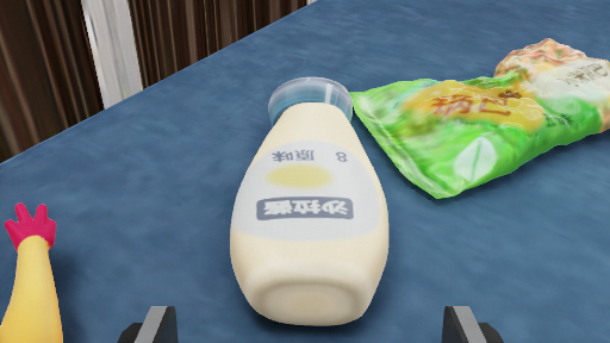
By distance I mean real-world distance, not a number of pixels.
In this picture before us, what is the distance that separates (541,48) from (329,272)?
0.27 m

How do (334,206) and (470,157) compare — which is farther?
(470,157)

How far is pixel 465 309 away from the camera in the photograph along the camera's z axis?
17.9 cm

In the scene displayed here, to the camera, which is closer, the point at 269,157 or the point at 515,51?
the point at 269,157

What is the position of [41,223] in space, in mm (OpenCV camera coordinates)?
(-118, 23, 262)

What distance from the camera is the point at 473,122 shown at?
342 millimetres

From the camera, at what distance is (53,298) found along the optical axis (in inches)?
8.89

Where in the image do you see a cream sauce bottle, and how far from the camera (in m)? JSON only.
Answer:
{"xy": [325, 278], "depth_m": 0.235}

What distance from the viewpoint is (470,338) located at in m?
0.17

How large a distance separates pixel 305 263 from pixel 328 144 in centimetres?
7.9

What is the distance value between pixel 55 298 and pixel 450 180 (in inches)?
8.32

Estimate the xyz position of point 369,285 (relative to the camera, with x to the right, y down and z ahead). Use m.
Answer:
(0.027, 0.047, 0.243)

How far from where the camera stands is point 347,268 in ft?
0.78

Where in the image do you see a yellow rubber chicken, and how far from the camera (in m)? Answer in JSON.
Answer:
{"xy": [36, 238], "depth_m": 0.252}

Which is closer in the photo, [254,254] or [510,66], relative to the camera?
[254,254]

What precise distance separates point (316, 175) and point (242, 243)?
0.05 metres

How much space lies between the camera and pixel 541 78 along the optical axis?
38.0 centimetres

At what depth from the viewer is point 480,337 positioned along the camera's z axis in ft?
0.54

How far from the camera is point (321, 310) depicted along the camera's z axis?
0.24 metres
